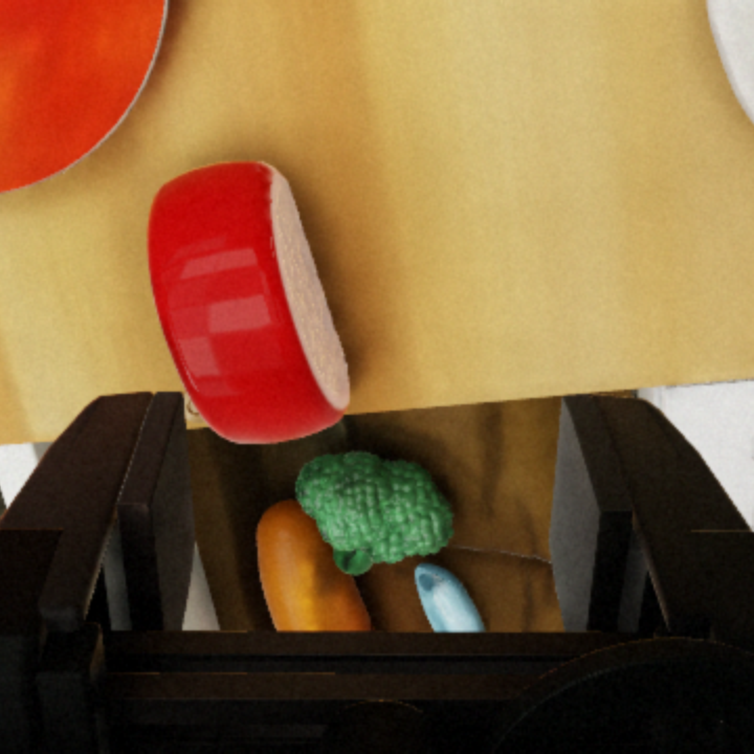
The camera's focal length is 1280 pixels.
<question>Is the spot at pixel [179, 57] to the gripper's left or to its right?</question>
<answer>left</answer>
<question>Operator here: in the gripper camera, should I jog up or down to aim at the green broccoli?</question>
<answer>down</answer>
<question>Relative to my fingertips, how far to the side is the green broccoli?</question>
<answer>0.7 cm right</answer>
<question>Measure how far the spot at pixel [179, 57] sits above or below the gripper's centerline in the wrist view.</question>
<answer>2.2 cm up</answer>
